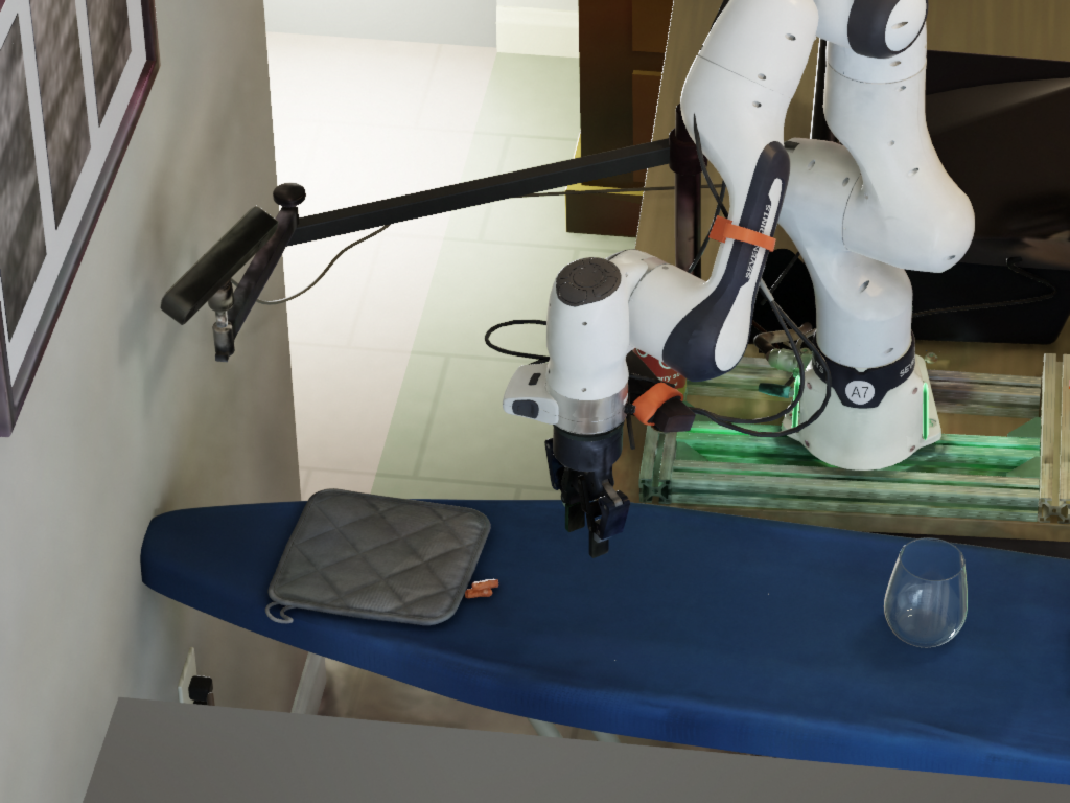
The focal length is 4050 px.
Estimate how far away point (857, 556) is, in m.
4.55
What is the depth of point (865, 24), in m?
4.25
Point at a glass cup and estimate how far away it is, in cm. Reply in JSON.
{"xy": [909, 601], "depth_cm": 437.7}
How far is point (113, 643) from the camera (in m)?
4.48
